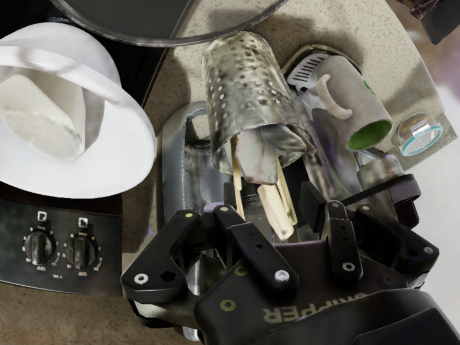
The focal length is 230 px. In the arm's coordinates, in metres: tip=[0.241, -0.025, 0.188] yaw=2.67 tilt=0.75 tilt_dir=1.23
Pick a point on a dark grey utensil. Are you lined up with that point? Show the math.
Dark grey utensil: at (285, 143)
Spot straight below the gripper: (224, 23)
Error right in the picture ≈ 0.026 m
Error up in the picture ≈ 0.000 m
Picture right, in the arm's axes = (cos(yaw), sin(yaw)) = (cos(2.67), sin(2.67)) = (-0.891, 0.454)
Picture up, in the arm's axes = (-sin(yaw), cos(yaw)) = (-0.454, -0.891)
Move = error right × picture right + error up × picture up = 0.026 × (-0.891, 0.454) + 0.000 × (-0.454, -0.891) = (-0.023, 0.012) m
Goal = tip + move = (0.241, -0.025) + (-0.023, 0.012) = (0.218, -0.013) m
Distance to move = √((-0.023)² + 0.012²) = 0.026 m
Lined up (within 0.02 m)? 0.026 ≥ 0.02, so no
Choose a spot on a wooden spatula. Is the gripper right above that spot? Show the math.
Wooden spatula: at (278, 210)
Spot straight below the gripper: (224, 23)
Error right in the picture ≈ 0.046 m
Error up in the picture ≈ -0.143 m
Picture right, in the arm's axes = (cos(yaw), sin(yaw)) = (cos(2.67), sin(2.67)) = (-0.891, 0.454)
Picture up, in the arm's axes = (-sin(yaw), cos(yaw)) = (-0.454, -0.891)
Move = error right × picture right + error up × picture up = 0.046 × (-0.891, 0.454) + (-0.143) × (-0.454, -0.891) = (0.024, 0.148) m
Goal = tip + move = (0.241, -0.025) + (0.024, 0.148) = (0.265, 0.123) m
Distance to move = √(0.024² + 0.148²) = 0.150 m
Lined up (within 0.02 m)? 0.150 ≥ 0.02, so no
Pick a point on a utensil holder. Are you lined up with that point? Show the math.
Utensil holder: at (219, 92)
Spot straight below the gripper: (224, 23)
Error right in the picture ≈ -0.020 m
Error up in the picture ≈ -0.036 m
Picture right, in the arm's axes = (cos(yaw), sin(yaw)) = (cos(2.67), sin(2.67)) = (-0.891, 0.454)
Picture up, in the arm's axes = (-sin(yaw), cos(yaw)) = (-0.454, -0.891)
Move = error right × picture right + error up × picture up = -0.020 × (-0.891, 0.454) + (-0.036) × (-0.454, -0.891) = (0.034, 0.023) m
Goal = tip + move = (0.241, -0.025) + (0.034, 0.023) = (0.275, -0.002) m
Distance to move = √(0.034² + 0.023²) = 0.041 m
Lined up (within 0.02 m)? 0.041 ≥ 0.02, so no
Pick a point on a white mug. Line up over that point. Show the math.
White mug: at (335, 87)
Spot straight below the gripper: (224, 23)
Error right in the picture ≈ 0.159 m
Error up in the picture ≈ -0.058 m
Picture right, in the arm's axes = (cos(yaw), sin(yaw)) = (cos(2.67), sin(2.67)) = (-0.891, 0.454)
Picture up, in the arm's axes = (-sin(yaw), cos(yaw)) = (-0.454, -0.891)
Move = error right × picture right + error up × picture up = 0.159 × (-0.891, 0.454) + (-0.058) × (-0.454, -0.891) = (-0.115, 0.124) m
Goal = tip + move = (0.241, -0.025) + (-0.115, 0.124) = (0.126, 0.099) m
Distance to move = √((-0.115)² + 0.124²) = 0.169 m
Lined up before moving (within 0.02 m)? 0.169 ≥ 0.02, so no
